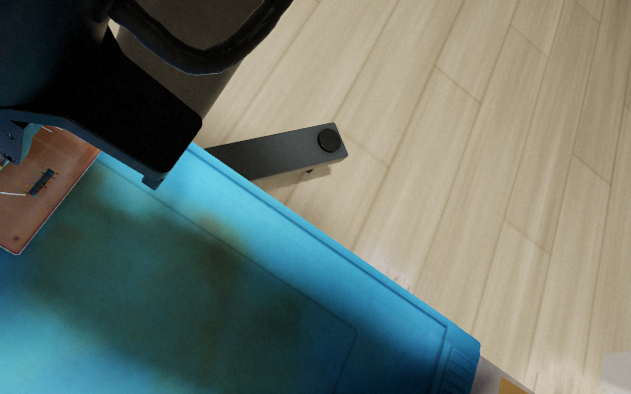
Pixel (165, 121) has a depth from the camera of 18cm.
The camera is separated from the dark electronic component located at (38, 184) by 27cm.
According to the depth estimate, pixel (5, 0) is 11cm from the camera.
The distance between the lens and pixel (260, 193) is 33cm.
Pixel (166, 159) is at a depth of 17cm.
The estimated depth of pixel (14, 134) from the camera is 18cm.
